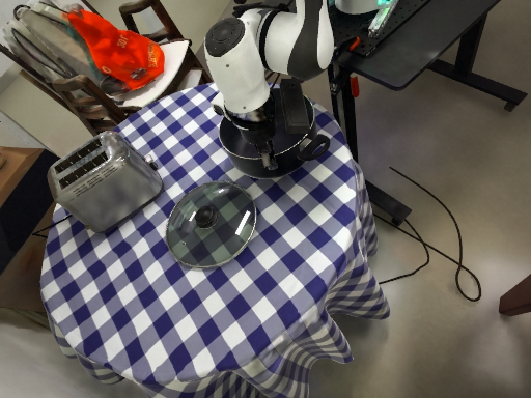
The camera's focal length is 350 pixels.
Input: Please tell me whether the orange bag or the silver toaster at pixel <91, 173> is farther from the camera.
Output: the orange bag
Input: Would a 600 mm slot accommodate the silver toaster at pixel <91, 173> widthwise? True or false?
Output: true
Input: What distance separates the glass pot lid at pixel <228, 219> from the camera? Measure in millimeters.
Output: 871 mm
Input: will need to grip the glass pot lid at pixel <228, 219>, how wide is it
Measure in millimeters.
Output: 248 mm
